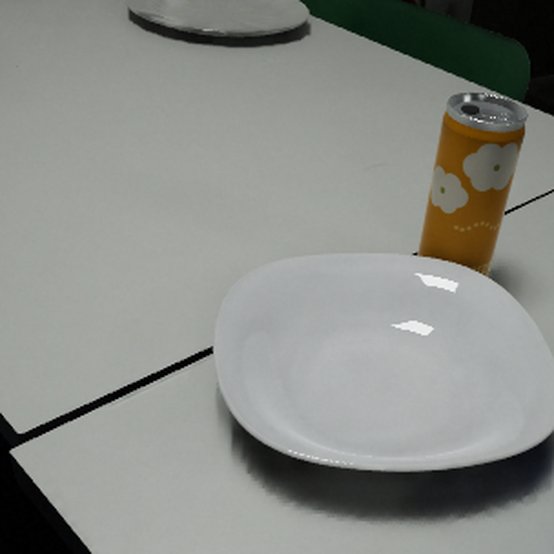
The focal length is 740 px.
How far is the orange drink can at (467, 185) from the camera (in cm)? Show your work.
Actual size ≈ 12.2 cm
Edges: (448, 262), (491, 95)
Apparent size = √((491 - 448)² + (262 - 95)²) = 172 px
Depth = focal length · actual size / apparent size = 740 · 12.2 / 172 = 52.5 cm
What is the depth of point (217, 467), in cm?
41.8
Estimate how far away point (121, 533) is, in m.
0.38
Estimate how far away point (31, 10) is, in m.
1.02
